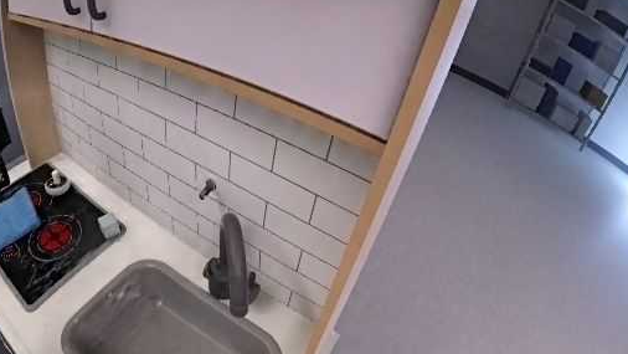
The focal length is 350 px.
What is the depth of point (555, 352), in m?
1.15
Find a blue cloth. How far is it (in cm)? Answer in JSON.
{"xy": [20, 208], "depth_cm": 39.8}
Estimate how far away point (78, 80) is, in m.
0.39
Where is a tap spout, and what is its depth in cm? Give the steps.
Pixel: (228, 229)
Edges: (228, 212), (238, 317)
Span in the image = √((238 - 228)² + (317 - 212)²) = 105 px
Real span ≈ 10.0 cm
Distance from the camera = focal length × real span / span in the image = 350 × 10.0 / 105 = 33.3 cm
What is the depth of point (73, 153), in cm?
50.3
